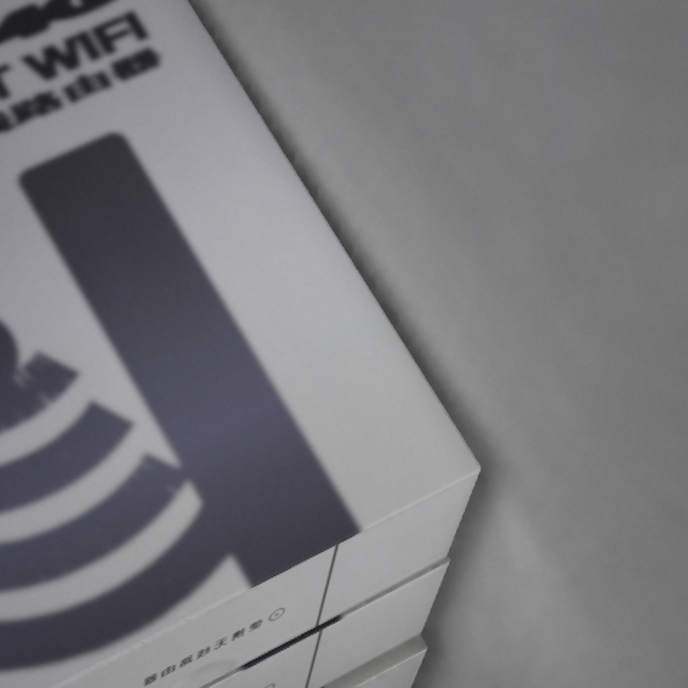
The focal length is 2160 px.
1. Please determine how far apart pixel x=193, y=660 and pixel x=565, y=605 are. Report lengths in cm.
~5.2 cm
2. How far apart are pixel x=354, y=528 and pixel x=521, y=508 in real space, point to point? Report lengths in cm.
~2.4 cm
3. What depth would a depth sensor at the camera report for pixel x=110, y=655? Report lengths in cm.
~27.6 cm
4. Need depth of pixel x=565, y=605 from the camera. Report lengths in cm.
~29.4 cm
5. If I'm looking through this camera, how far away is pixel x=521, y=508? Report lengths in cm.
~29.2 cm
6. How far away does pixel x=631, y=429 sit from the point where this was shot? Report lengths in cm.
~24.7 cm
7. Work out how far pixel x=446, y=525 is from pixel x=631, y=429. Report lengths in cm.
~6.5 cm
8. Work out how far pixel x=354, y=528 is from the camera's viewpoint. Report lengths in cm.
~28.6 cm
